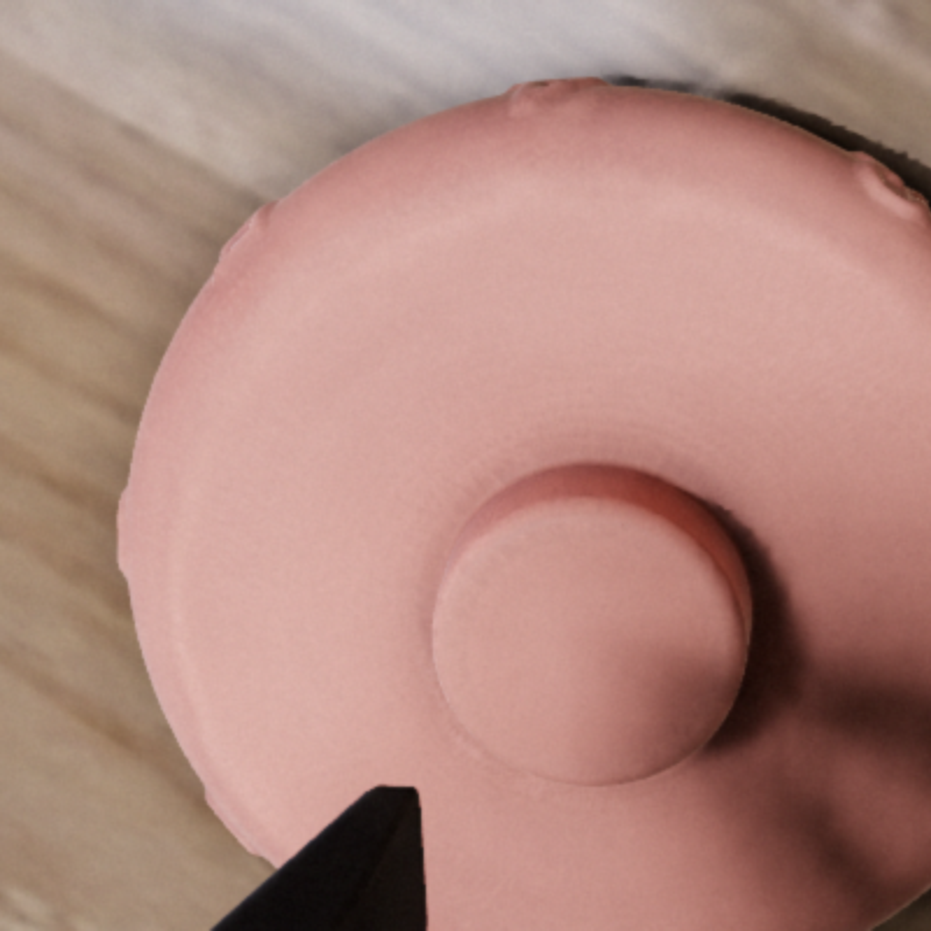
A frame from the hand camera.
(1) how much further forward from the jaw tips to the red disc at x=736, y=573
Solution: 3.6 cm
